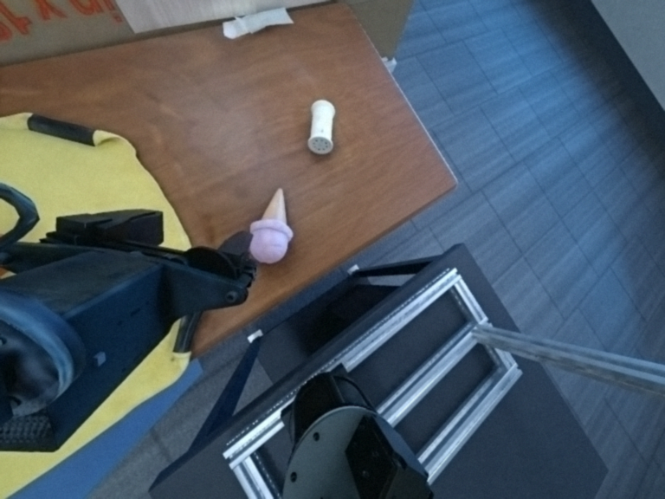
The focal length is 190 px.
Let me know the depth of the white cylinder seen at (319, 107). 230 mm.
Who's farther from the camera here, the ice cream cone toy seen at (273, 249) or the spot at pixel (571, 432)? The spot at pixel (571, 432).
What's the camera's distance to the spot at pixel (354, 471)? 131 mm.
which one is more distant the spot at pixel (506, 291) or the spot at pixel (129, 28) The spot at pixel (506, 291).
